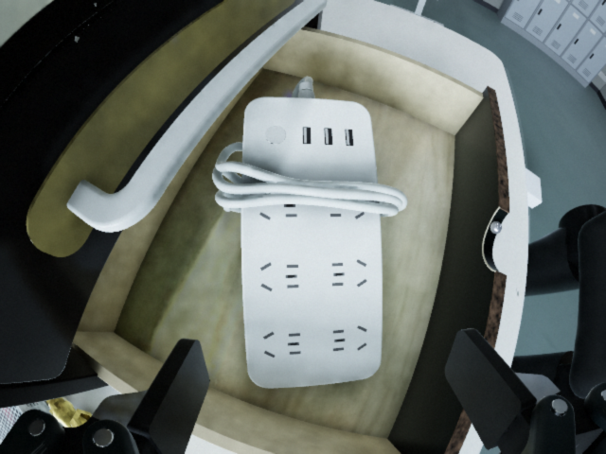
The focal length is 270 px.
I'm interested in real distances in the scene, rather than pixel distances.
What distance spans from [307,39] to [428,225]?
213 millimetres

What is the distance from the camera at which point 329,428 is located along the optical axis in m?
0.154

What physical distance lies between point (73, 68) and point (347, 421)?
242 millimetres

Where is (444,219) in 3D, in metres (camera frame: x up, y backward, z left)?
(0.006, -0.218, -0.128)

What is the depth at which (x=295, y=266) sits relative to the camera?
0.495 ft

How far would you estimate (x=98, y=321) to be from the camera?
14.9 centimetres

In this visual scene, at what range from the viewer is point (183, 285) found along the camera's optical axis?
18.8 cm

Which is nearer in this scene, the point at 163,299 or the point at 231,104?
the point at 163,299

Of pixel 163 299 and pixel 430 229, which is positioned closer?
pixel 163 299

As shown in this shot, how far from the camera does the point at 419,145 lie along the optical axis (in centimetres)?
24.5

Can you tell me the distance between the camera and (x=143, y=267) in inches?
7.48

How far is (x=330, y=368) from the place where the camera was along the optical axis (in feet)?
0.483

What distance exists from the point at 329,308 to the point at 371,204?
6.6 centimetres

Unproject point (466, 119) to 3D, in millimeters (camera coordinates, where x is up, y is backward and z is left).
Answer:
(113, -228, -171)

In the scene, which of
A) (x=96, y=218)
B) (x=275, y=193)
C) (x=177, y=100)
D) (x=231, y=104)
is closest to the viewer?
(x=96, y=218)

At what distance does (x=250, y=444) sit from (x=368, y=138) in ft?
0.628

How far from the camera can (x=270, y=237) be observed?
151 mm
